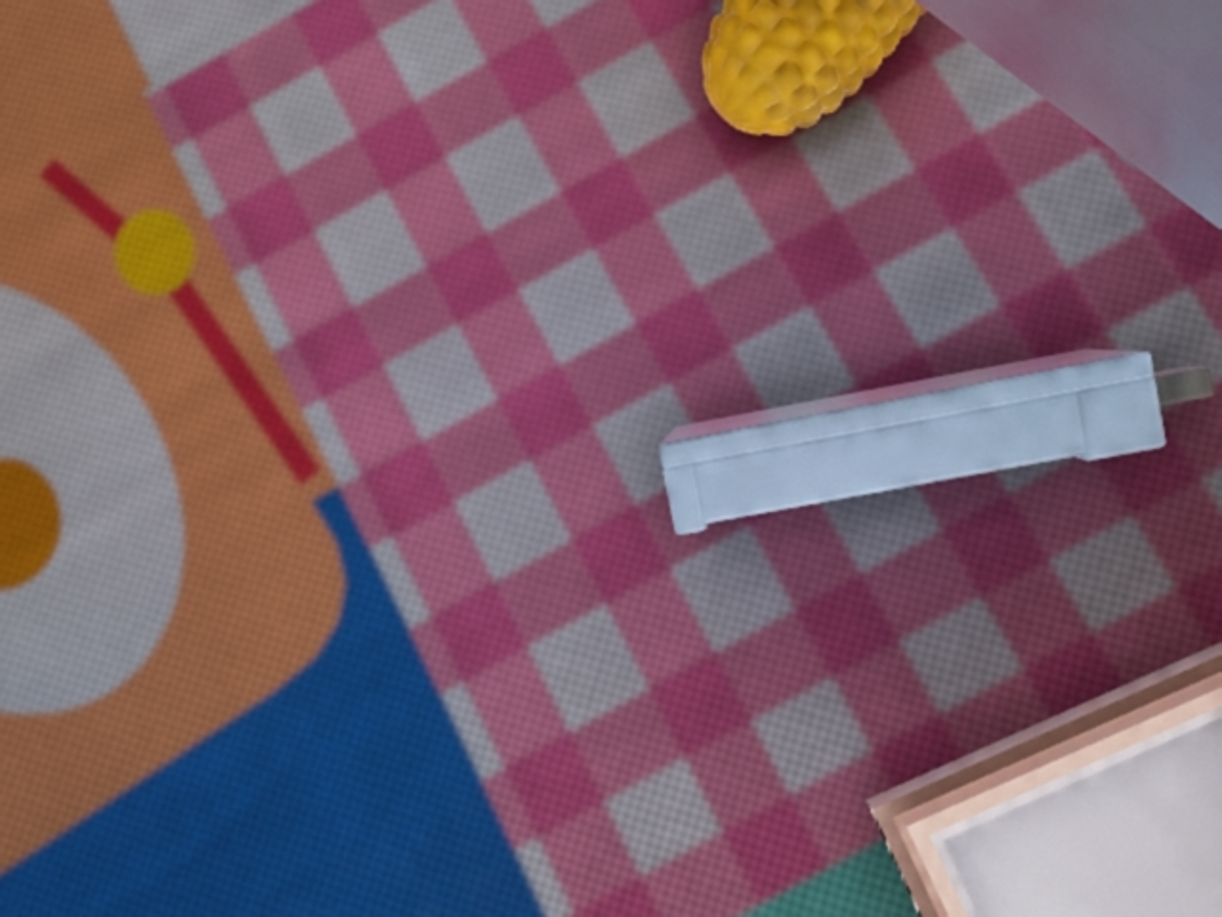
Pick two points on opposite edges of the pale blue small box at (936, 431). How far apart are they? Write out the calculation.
Real size ≈ 8.5 cm
Edge pixels: (664, 481), (1212, 382)
Size in pixels = √((1212 - 664)² + (481 - 382)²) = 557 px
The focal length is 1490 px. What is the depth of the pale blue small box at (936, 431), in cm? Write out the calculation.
Depth = focal length × real size / size in pixels = 1490 × 8.5 / 557 = 22.7 cm
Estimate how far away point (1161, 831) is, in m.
0.237
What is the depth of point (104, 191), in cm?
29.2
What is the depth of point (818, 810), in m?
0.251
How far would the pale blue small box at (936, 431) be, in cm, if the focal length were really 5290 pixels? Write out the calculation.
Depth = focal length × real size / size in pixels = 5290 × 8.5 / 557 = 80.7 cm
